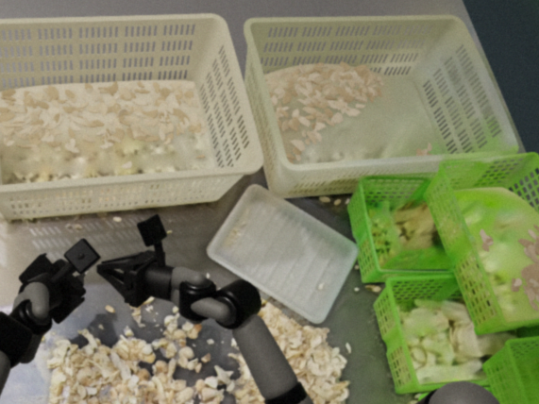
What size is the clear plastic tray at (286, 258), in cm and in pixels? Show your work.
Physical size: about 26.7 cm
Edges: (228, 216), (341, 287)
Size in the image = sqrt((341 - 228)^2 + (287 - 216)^2) = 133 px
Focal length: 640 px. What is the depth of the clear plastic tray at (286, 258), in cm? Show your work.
Depth = focal length * physical size / size in the image = 640 * 26.7 / 133 = 128.5 cm
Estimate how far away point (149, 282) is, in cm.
103.7
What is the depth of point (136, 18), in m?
1.28
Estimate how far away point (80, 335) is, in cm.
116.9
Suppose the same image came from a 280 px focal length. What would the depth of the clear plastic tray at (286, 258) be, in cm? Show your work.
Depth = focal length * physical size / size in the image = 280 * 26.7 / 133 = 56.2 cm
